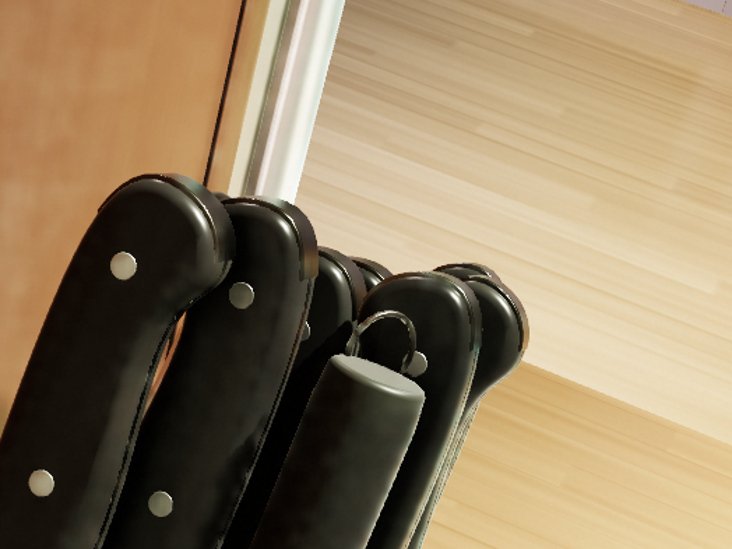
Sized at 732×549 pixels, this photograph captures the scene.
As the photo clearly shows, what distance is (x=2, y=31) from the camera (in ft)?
1.346

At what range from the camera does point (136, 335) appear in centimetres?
36.2

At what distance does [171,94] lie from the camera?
0.525 meters

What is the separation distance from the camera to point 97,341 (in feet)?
1.194

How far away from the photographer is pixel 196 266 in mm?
359

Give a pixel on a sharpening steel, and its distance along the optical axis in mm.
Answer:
[313,484], 365 mm

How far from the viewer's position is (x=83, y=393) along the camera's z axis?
0.365 metres

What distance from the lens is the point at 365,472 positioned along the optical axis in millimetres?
365
